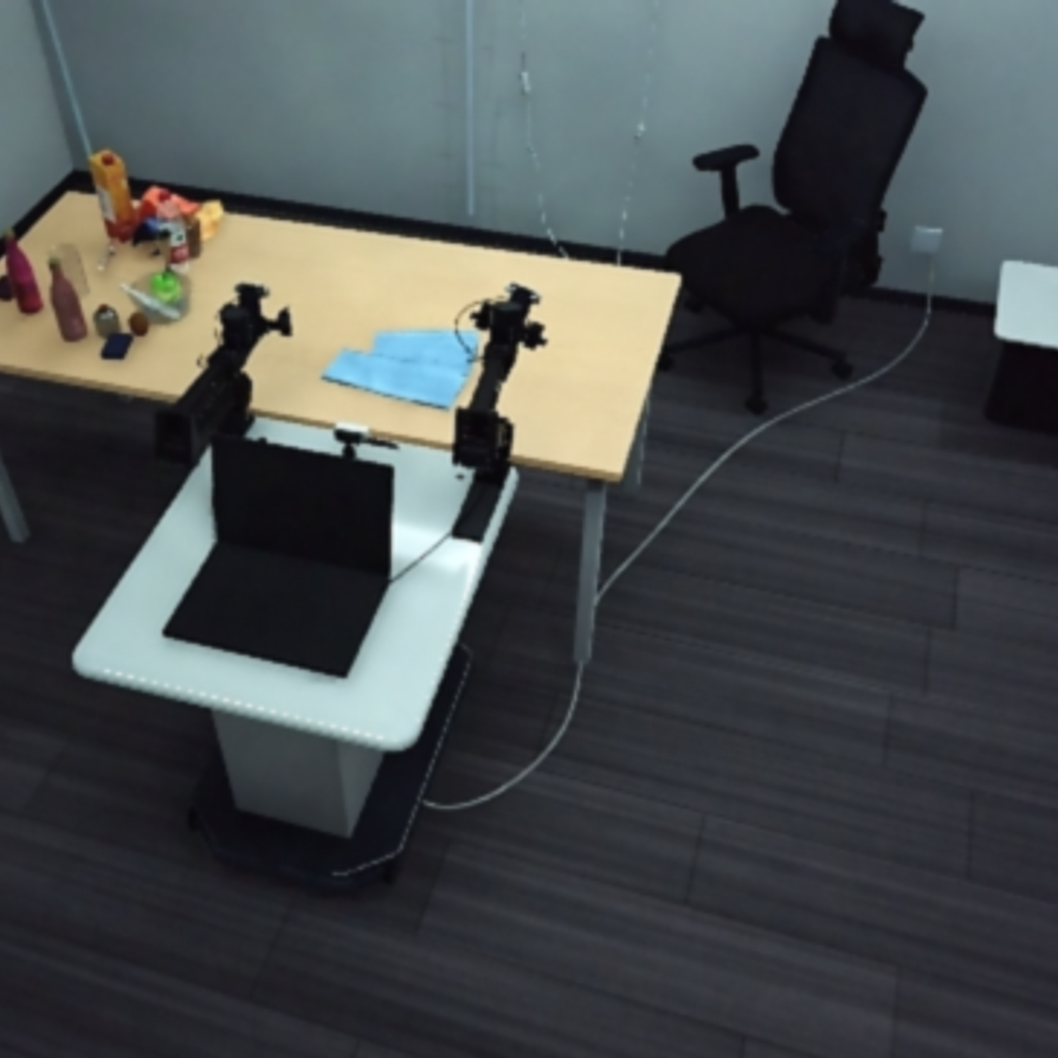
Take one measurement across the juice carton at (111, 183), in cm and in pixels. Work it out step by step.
Real size ≈ 24.3 cm
Opposite edges: (103, 151), (125, 239)
Apparent size = √((125 − 103)² + (239 − 151)²) = 91 px
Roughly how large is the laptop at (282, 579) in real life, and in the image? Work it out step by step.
Real size ≈ 41.0 cm
Opposite edges: (264, 660), (312, 450)
Apparent size = √((312 − 264)² + (660 − 450)²) = 215 px
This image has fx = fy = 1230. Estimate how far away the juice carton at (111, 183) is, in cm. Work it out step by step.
Distance = focal length × real size ÷ apparent size = 1230 × 24.3 ÷ 91 = 328.5 cm
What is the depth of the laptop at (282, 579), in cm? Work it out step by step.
Distance = focal length × real size ÷ apparent size = 1230 × 41.0 ÷ 215 = 234.6 cm
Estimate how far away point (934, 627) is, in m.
3.240
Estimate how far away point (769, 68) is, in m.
3.862
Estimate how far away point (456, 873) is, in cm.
278.9
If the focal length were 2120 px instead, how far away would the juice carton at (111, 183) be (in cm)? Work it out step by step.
Distance = focal length × real size ÷ apparent size = 2120 × 24.3 ÷ 91 = 566.1 cm
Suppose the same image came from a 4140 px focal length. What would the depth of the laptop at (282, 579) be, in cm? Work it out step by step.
Distance = focal length × real size ÷ apparent size = 4140 × 41.0 ÷ 215 = 789.5 cm
